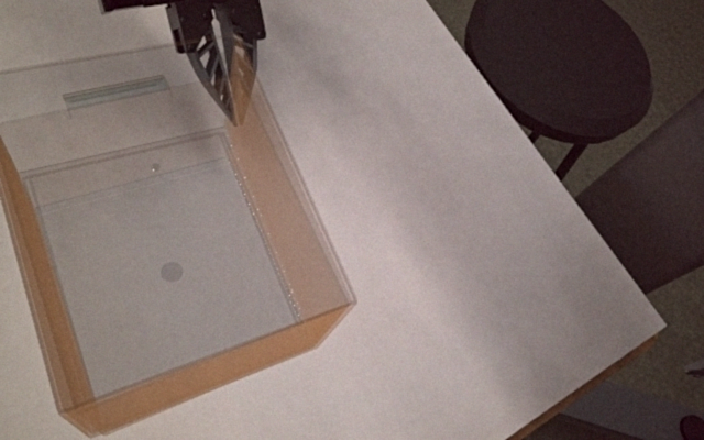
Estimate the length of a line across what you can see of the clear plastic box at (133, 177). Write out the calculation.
True span ≈ 20.6 cm
Opposite edges: (83, 56), (220, 387)
Span in pixels = √((220 - 83)² + (387 - 56)²) = 358 px
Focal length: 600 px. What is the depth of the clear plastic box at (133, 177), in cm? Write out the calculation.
Depth = focal length × true span / span in pixels = 600 × 20.6 / 358 = 34.5 cm
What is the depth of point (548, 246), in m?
0.514
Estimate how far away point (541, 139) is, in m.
1.522
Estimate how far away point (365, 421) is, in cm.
40.9
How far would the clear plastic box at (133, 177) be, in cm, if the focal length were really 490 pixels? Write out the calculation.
Depth = focal length × true span / span in pixels = 490 × 20.6 / 358 = 28.2 cm
